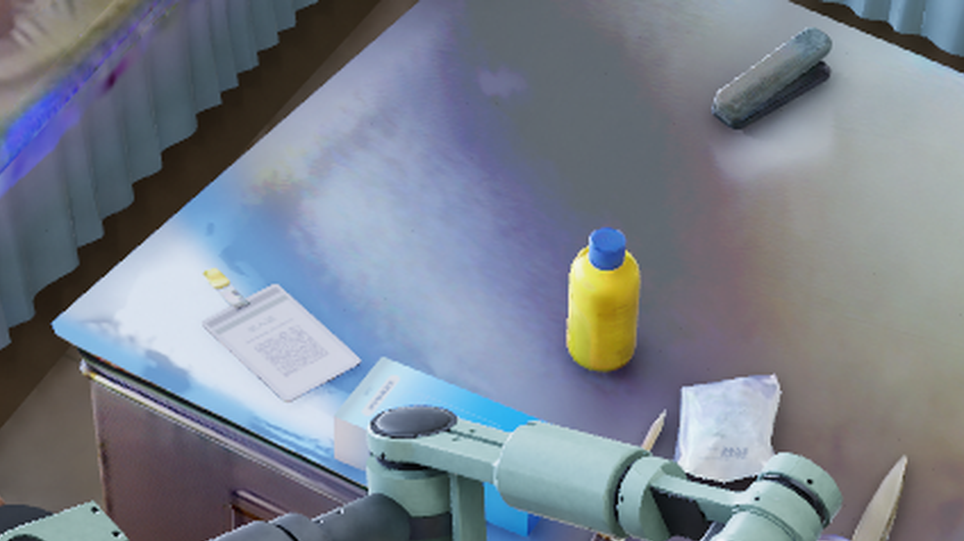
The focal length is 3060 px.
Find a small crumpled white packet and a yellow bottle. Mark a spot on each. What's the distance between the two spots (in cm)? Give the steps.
Small crumpled white packet: pixel (724, 421), depth ≈ 248.3 cm
Yellow bottle: pixel (603, 319), depth ≈ 250.8 cm
Offset across the image ≈ 13.0 cm
Depth offset = 250.8 - 248.3 = 2.5 cm
Distance = √(offset across the image² + depth offset²) = √(13.0² + 2.5²) = 13.2 cm
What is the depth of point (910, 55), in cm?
288.0
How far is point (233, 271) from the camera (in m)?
2.602
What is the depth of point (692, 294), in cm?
263.2
